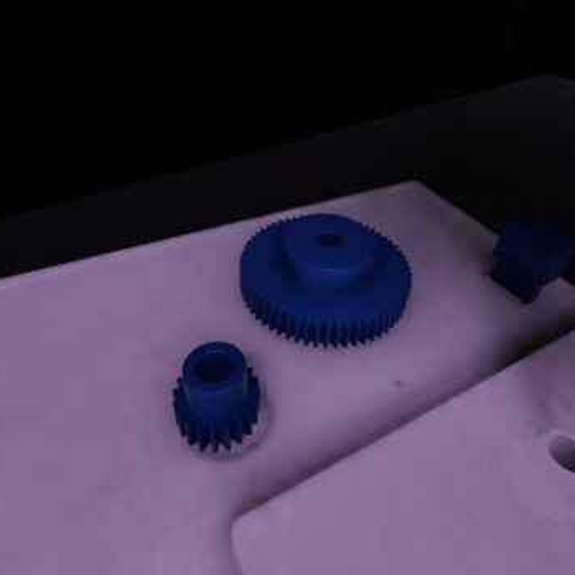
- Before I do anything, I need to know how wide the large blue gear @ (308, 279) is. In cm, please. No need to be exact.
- 6 centimetres
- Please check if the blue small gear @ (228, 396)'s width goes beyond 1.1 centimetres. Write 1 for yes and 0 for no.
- 1
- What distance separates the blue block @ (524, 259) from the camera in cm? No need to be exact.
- 15 centimetres
